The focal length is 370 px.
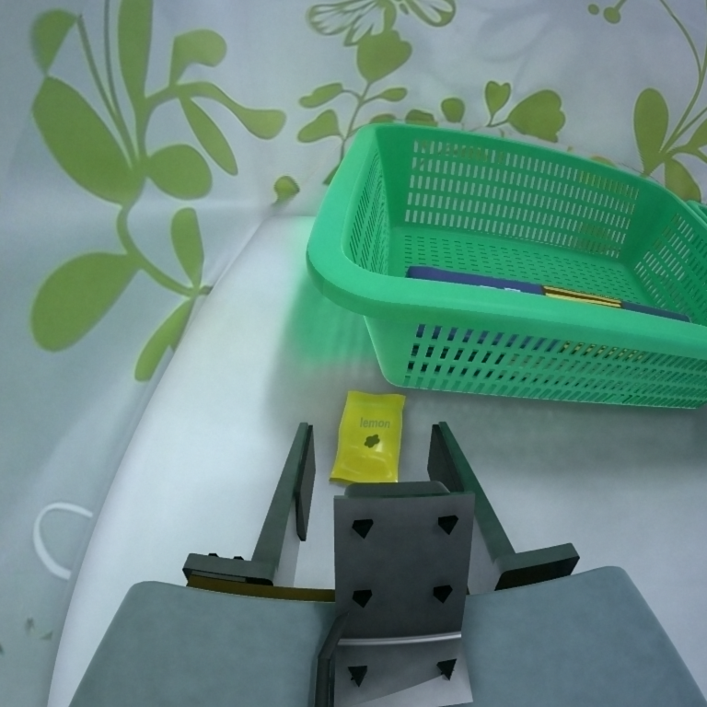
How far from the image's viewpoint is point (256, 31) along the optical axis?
233 mm

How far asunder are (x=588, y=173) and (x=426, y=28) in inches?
8.53

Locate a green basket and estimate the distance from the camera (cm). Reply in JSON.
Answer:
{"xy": [366, 190], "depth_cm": 22.5}

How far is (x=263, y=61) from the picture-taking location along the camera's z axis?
256mm

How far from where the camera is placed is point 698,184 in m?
0.254

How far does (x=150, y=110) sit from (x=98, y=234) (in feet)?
0.292

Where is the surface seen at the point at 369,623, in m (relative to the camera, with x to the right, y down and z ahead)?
(0.003, 0.056, 0.062)

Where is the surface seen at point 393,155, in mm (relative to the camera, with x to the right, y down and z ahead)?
(38, -187, 311)

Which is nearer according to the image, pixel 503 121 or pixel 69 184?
pixel 69 184

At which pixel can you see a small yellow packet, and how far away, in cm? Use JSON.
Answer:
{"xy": [357, 452], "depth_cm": 19.0}

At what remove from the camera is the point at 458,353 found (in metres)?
0.212

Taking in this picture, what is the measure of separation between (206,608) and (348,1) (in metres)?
0.391

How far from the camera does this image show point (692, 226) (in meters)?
0.235

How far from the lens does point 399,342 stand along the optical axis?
7.09 inches

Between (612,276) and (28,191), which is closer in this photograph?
(28,191)

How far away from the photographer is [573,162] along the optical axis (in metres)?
0.283

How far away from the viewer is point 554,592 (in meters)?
0.071

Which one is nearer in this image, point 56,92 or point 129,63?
point 56,92

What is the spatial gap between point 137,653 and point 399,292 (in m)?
0.135
